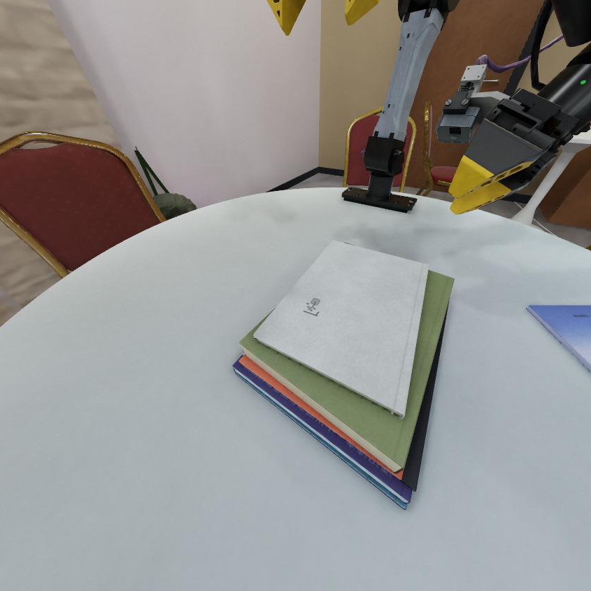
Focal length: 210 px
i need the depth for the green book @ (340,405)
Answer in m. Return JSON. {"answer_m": 0.183}
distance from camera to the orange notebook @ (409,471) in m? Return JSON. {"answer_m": 0.171}
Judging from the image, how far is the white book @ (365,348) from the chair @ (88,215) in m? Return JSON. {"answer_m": 0.969}
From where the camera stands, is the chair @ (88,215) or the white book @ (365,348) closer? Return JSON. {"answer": "white book"}
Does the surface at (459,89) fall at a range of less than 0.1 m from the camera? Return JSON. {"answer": false}
